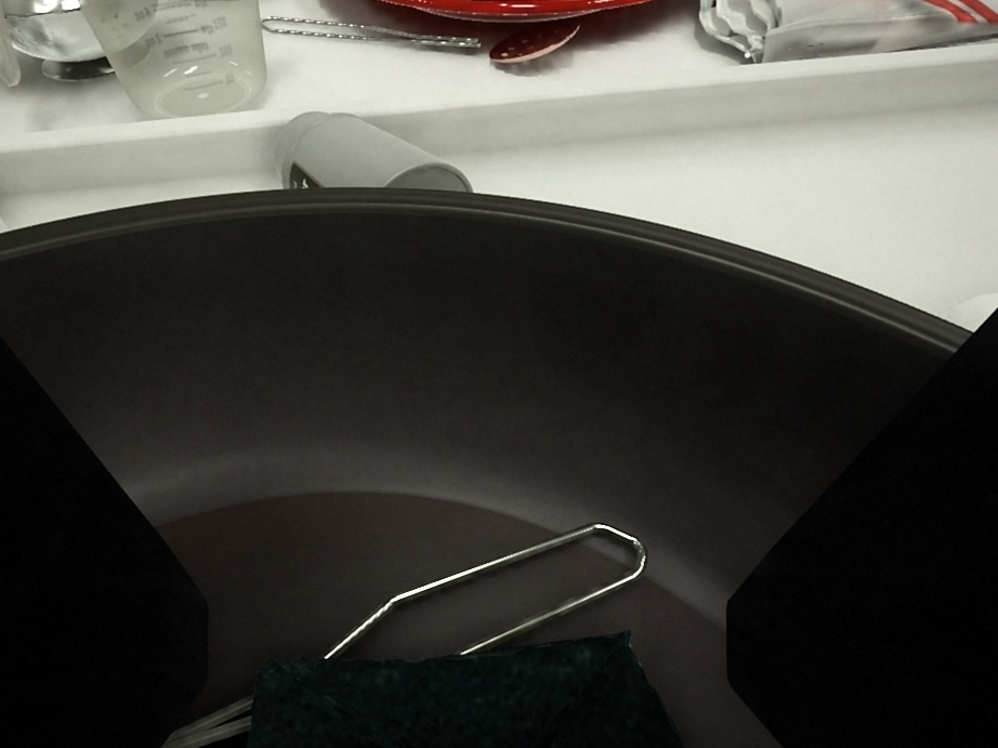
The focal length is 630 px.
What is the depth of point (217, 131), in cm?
22.9
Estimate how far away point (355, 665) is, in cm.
10.1
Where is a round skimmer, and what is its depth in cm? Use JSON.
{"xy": [553, 26], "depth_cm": 33.7}
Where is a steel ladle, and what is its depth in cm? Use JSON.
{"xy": [552, 613], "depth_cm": 12.3}
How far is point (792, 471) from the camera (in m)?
0.124
